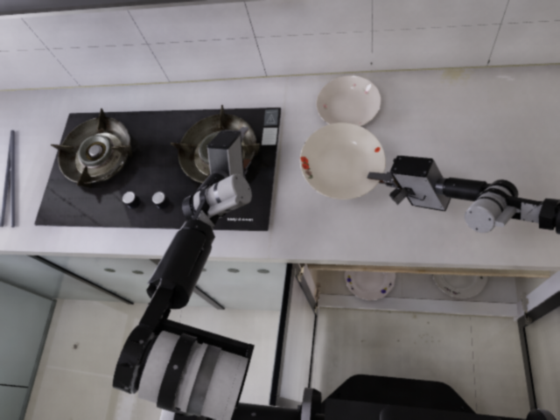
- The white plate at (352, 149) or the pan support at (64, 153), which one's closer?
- the white plate
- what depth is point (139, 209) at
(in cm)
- approximately 138 centimetres
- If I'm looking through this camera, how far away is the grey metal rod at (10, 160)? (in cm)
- approximately 153 centimetres
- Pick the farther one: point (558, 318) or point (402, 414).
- point (558, 318)
